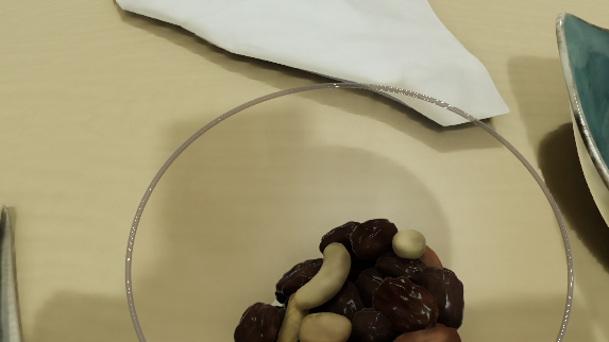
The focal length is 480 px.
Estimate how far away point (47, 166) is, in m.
0.190
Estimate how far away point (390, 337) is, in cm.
11.9
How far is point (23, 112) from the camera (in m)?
0.213
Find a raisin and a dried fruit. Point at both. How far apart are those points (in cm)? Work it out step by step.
Raisin: at (447, 304), depth: about 11.9 cm
Dried fruit: at (403, 304), depth: about 11.9 cm
Gap in the image plane: about 1.2 cm
Depth gap = 11.9 - 11.9 = 0.0 cm
Straight-line distance = sqrt(gap in the image plane^2 + depth gap^2) = sqrt(1.2^2 + 0.0^2) = 1.2 cm
